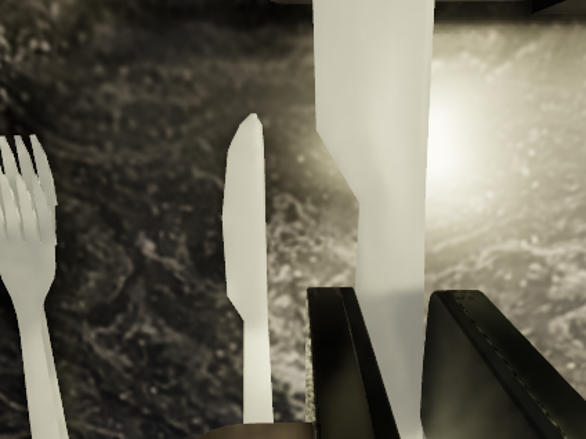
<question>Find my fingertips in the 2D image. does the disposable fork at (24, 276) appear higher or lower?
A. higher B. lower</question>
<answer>A</answer>
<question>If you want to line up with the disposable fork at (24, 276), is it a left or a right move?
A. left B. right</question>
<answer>A</answer>
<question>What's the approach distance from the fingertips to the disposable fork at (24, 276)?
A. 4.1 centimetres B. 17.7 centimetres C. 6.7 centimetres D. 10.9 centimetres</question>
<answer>D</answer>
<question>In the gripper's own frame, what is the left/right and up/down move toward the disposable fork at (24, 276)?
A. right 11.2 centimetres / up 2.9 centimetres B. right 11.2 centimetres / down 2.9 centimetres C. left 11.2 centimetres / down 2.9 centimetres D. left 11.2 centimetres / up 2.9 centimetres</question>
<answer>C</answer>
